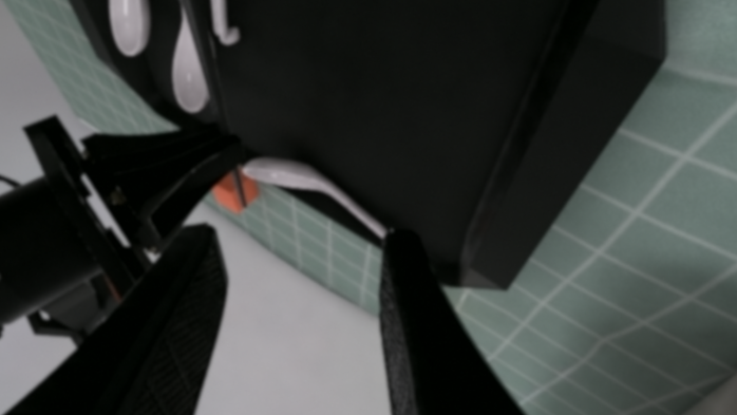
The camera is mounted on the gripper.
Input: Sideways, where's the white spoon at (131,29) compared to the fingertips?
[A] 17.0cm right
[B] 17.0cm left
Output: [B]
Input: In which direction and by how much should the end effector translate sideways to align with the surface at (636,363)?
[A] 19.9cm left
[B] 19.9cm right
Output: [B]
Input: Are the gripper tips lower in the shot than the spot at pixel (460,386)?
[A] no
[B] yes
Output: [A]
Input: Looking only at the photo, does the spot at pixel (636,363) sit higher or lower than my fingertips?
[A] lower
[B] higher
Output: [A]
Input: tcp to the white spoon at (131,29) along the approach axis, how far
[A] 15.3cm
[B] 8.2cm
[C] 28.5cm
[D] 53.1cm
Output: [C]
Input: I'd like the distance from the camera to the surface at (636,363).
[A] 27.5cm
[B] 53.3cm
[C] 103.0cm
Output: [A]
